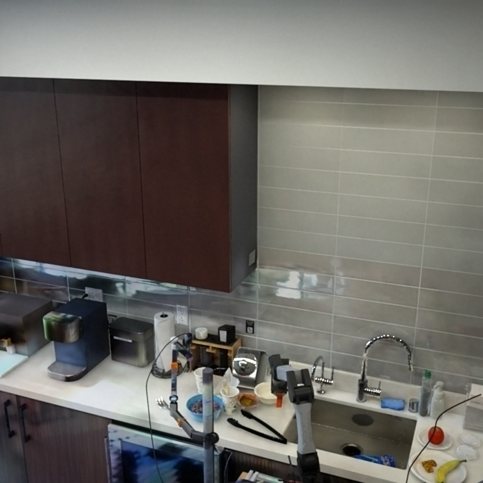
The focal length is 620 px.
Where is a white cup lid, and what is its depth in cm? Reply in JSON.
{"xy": [466, 453], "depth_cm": 269.2}
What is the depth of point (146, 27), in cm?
231.1
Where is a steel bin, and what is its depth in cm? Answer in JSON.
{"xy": [128, 350], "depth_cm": 340.0}
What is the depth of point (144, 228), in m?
2.929
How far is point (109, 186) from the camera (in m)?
2.931
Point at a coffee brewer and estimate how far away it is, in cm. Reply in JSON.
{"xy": [84, 319], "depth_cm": 326.3}
